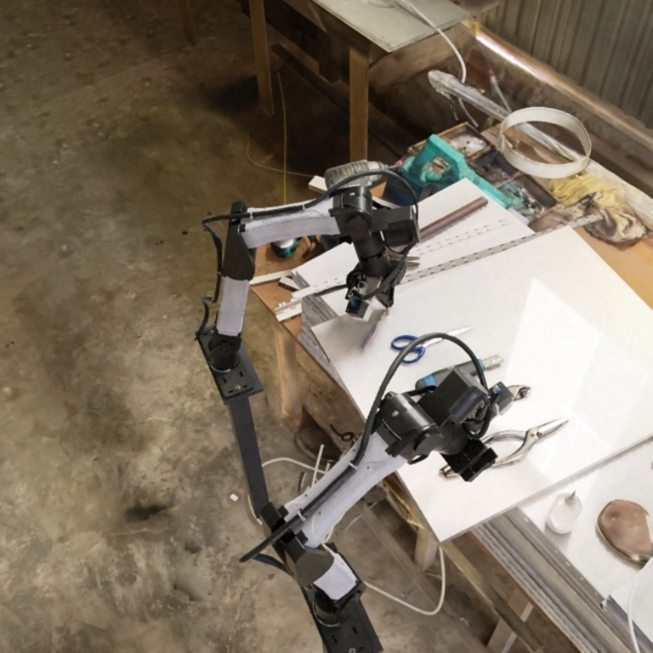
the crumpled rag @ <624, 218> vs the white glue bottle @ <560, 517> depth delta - 0.75 m.
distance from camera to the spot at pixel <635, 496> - 1.33 m.
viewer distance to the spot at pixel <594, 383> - 1.46 m.
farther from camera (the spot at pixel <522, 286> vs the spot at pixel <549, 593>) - The spot at pixel <522, 286>.
